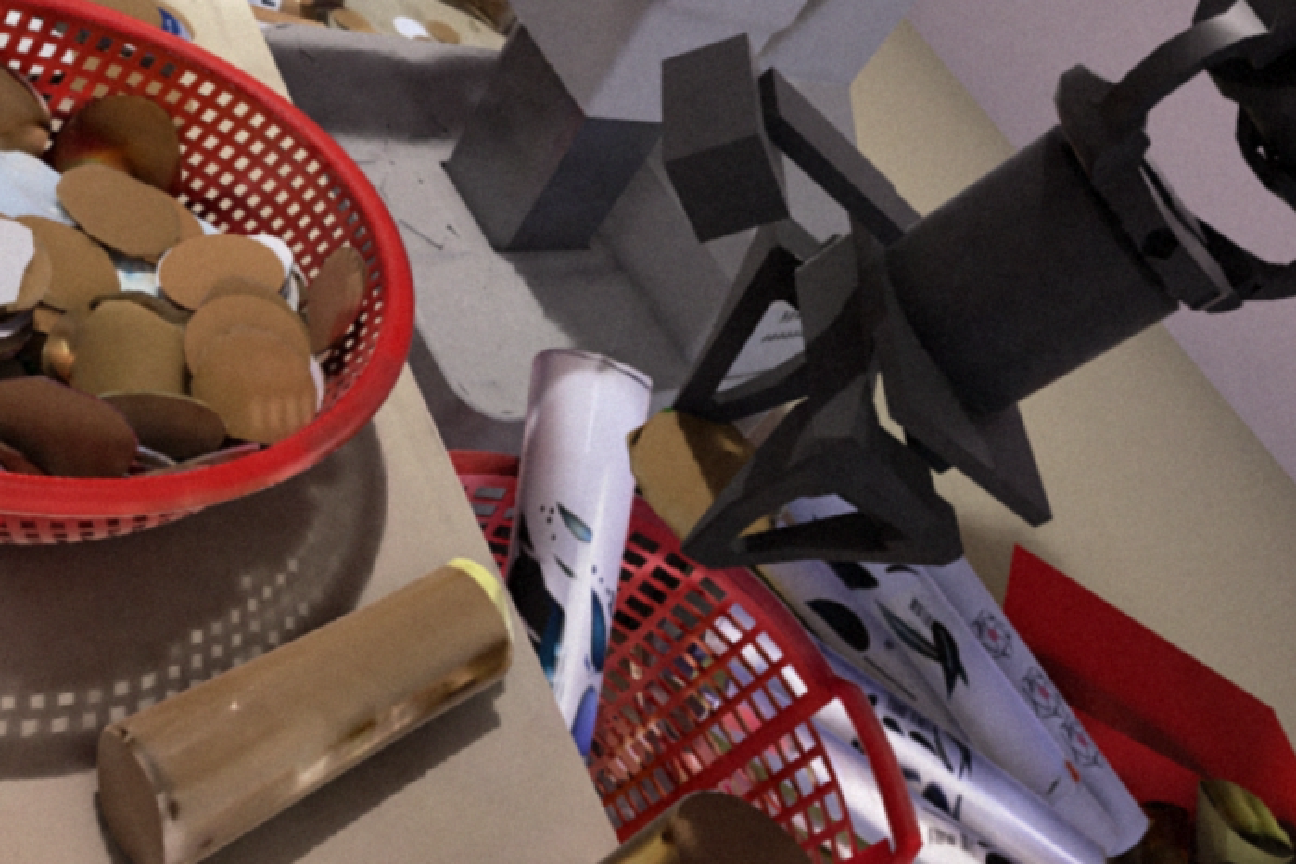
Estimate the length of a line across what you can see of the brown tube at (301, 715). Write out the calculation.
Physical span ≈ 5.5 cm
Opposite edges: (265, 654), (337, 774)
Apparent span = √((337 - 265)² + (774 - 654)²) = 140 px
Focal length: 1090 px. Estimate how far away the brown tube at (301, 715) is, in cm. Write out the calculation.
Distance = focal length · physical span / apparent span = 1090 · 5.5 / 140 = 42.8 cm
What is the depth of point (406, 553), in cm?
54.4
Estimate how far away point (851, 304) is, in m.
0.29
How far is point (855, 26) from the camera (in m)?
1.09
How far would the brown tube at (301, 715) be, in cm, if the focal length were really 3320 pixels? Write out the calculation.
Distance = focal length · physical span / apparent span = 3320 · 5.5 / 140 = 130.4 cm
